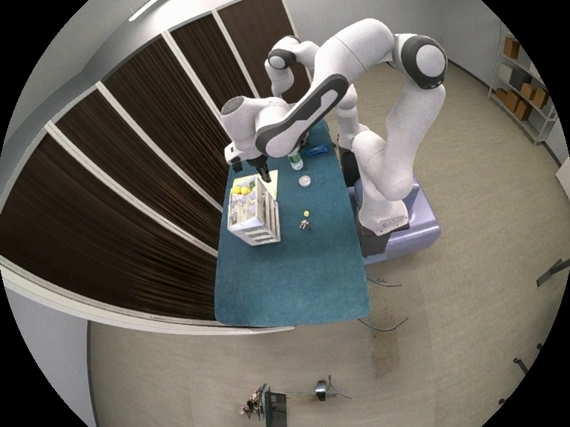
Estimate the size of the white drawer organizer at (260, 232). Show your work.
True size ≈ 31.4 cm
Opposite edges: (249, 178), (254, 245)
Size in pixels = √((254 − 249)² + (245 − 178)²) = 67 px
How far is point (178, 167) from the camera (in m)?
1.290
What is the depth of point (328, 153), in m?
1.090
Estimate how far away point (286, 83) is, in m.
0.821
